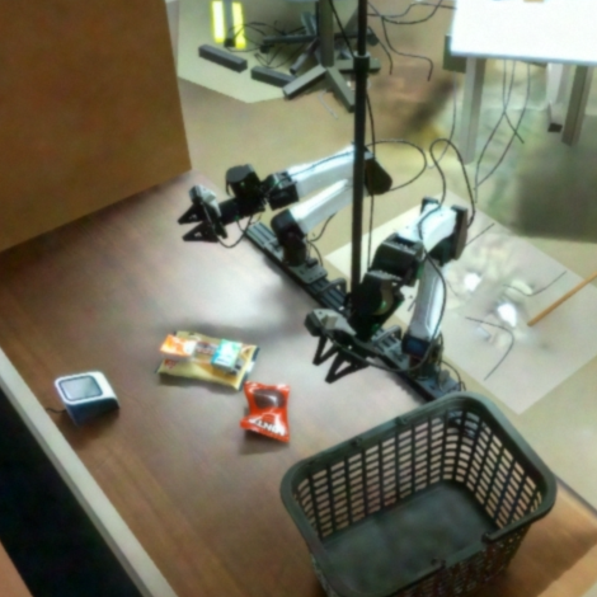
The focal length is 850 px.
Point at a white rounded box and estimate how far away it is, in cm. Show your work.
Location: (98, 395)
Edge pixels: (64, 405), (109, 383)
Apparent span = sqrt((109 - 64)**2 + (405 - 383)**2) = 50 px
Actual span ~ 11.6 cm
Depth = focal length * actual span / apparent span = 850 * 11.6 / 50 = 197.2 cm
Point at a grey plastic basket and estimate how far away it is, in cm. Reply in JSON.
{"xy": [442, 539], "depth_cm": 166.5}
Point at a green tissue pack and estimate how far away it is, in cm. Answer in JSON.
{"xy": [220, 360], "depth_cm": 195.4}
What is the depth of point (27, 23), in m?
1.98
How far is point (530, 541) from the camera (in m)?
1.70
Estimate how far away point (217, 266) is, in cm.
225.9
